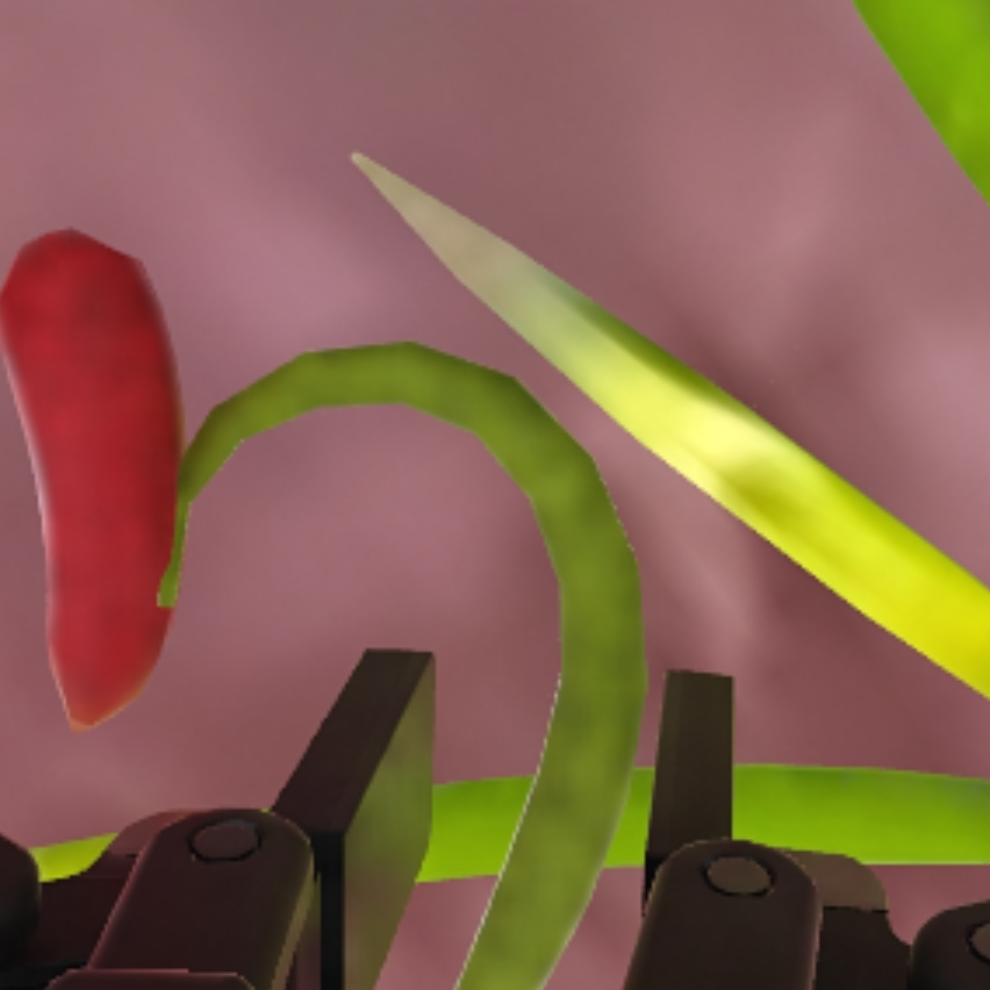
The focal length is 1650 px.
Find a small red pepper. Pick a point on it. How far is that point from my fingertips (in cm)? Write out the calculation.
Where the fingertips would meet: pixel (547, 753), depth ≈ 16.5 cm
Small red pepper: pixel (92, 507), depth ≈ 18.2 cm
Ahead = object depth - fingertip depth = 18.2 - 16.5 = 1.7 cm
Right of the fingertips ≈ -5.2 cm
Down from the fingertips ≈ -2.4 cm
Straight-line distance = sqrt(ahead^2 + right^2 + down^2) = sqrt(1.7^2 + (-5.2)^2 + (-2.4)^2) = 6.0 cm
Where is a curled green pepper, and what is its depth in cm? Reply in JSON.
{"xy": [562, 838], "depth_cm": 18.7}
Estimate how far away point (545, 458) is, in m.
0.186
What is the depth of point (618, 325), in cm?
18.3
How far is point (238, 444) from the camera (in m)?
0.189
